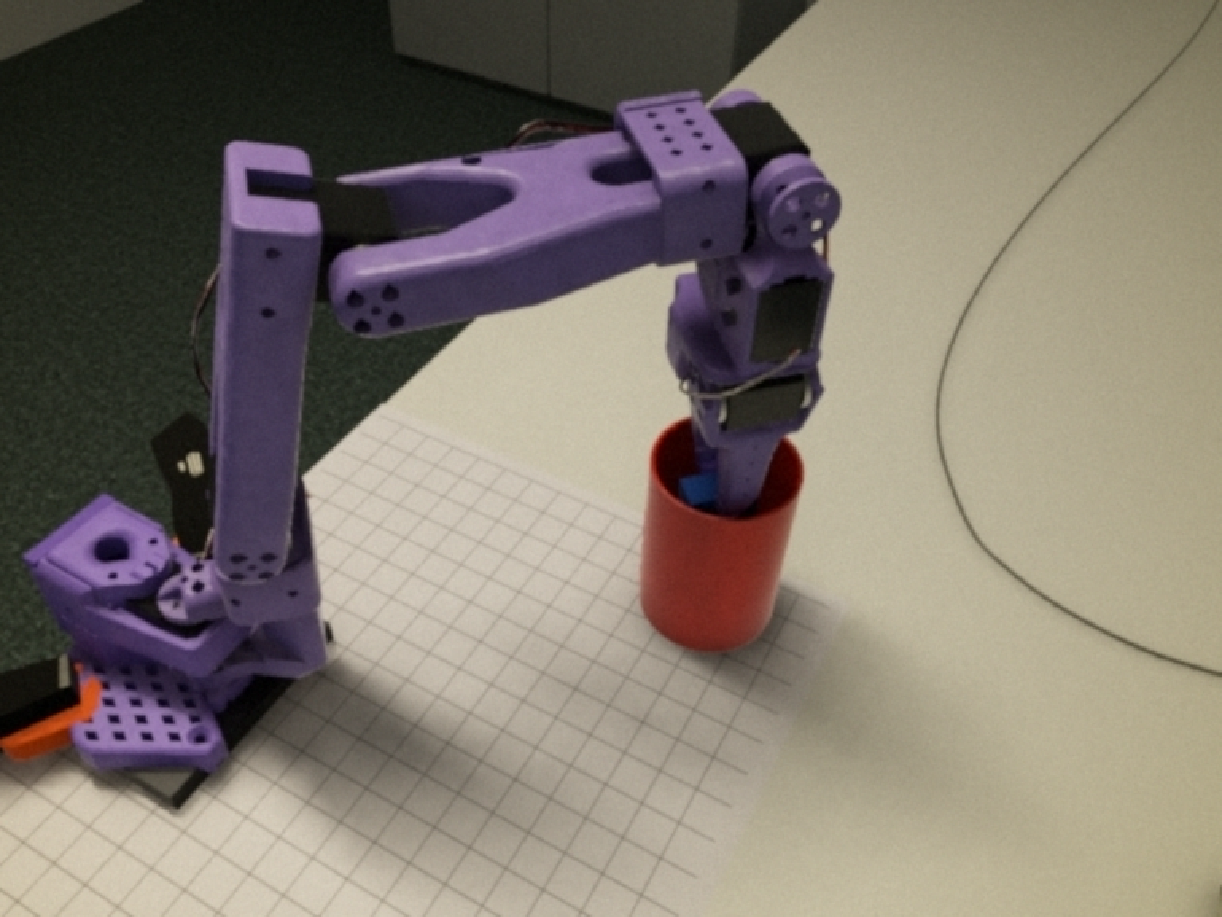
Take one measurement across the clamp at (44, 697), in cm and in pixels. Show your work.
Physical span ≈ 3.7 cm
Endpoints: (34, 662), (60, 746)
Span in the image = √((60 − 34)² + (746 − 662)²) = 88 px
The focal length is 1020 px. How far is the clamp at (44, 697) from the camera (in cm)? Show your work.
Depth = focal length × physical span ÷ span in the image = 1020 × 3.7 ÷ 88 = 42.9 cm
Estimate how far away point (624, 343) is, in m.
0.66
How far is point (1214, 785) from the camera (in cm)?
44.8
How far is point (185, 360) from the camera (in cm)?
176.0
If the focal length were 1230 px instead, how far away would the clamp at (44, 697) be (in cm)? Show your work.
Depth = focal length × physical span ÷ span in the image = 1230 × 3.7 ÷ 88 = 51.7 cm
